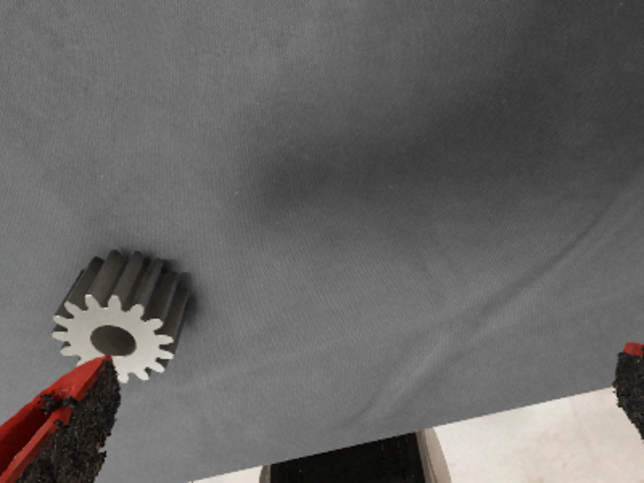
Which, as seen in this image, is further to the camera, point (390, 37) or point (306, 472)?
point (306, 472)

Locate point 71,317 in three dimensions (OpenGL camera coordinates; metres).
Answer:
(-0.083, -0.025, -0.165)

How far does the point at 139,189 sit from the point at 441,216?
10.1cm

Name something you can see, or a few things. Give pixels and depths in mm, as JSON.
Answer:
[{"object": "gear", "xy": [118, 300], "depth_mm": 159}]

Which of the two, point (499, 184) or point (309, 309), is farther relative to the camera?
point (309, 309)

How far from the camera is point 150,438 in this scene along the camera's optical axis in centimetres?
24.3

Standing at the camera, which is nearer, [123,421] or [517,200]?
[517,200]

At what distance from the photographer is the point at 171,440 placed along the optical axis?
24.4cm

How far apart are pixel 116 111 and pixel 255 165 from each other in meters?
0.045

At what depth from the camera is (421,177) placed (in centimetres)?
16.6

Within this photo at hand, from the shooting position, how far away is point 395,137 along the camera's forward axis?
158mm

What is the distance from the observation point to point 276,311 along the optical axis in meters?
0.197

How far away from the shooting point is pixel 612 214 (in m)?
0.175

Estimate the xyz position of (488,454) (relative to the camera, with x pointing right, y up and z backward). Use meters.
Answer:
(0.578, -0.744, -1.813)

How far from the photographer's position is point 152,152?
0.520 ft

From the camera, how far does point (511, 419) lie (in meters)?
1.702

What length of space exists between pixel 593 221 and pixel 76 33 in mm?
171
